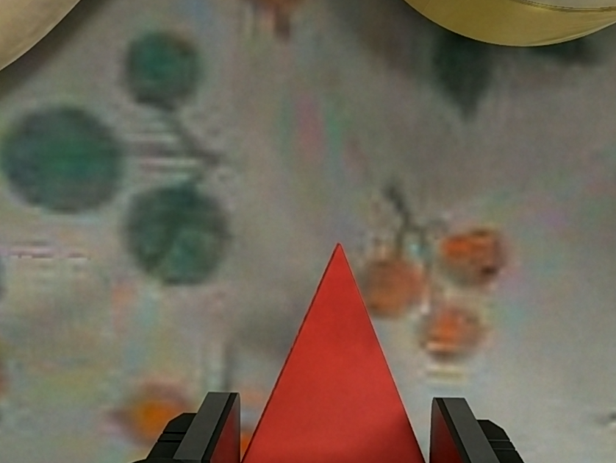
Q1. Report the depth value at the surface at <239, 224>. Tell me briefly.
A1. Approximately 20.4 centimeters.

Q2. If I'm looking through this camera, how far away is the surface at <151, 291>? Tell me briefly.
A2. About 20.7 centimeters from the camera.

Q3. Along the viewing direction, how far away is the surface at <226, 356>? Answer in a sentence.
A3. I'd estimate 20.9 centimeters.

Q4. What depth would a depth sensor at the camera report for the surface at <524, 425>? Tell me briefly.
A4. 20.8 centimeters from the camera.

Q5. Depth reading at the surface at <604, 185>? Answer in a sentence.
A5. I'd estimate 19.8 centimeters.

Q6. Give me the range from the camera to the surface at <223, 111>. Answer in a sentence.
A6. That's 20.0 centimeters.

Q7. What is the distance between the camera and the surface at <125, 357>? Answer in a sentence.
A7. That's 21.0 centimeters.

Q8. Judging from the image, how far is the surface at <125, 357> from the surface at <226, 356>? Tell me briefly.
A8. roughly 3.1 centimeters

